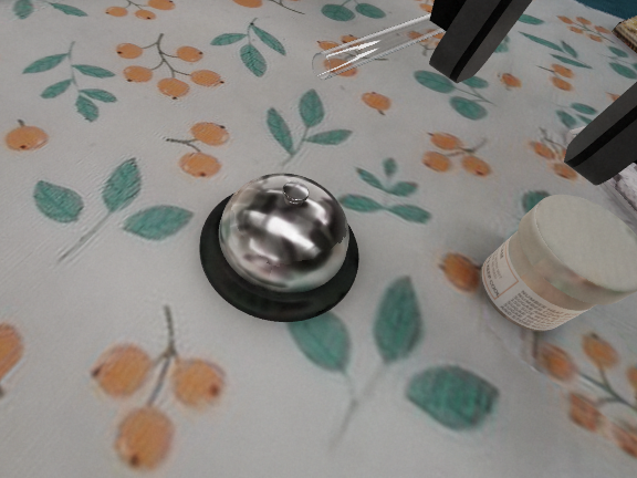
Under 450mm from the camera, the white jar near (501,284)? Write 1 for yes and 0 for no.
1
Quick one: depth of the glass tube near (335,61), in millimetres? Leave out the unit.
300
Which one's further back, the surface at (432,38) or the surface at (22,180)?
surface at (432,38)
At what distance from the camera does the surface at (567,377) appear, in millimetres? Leave out the unit.
203
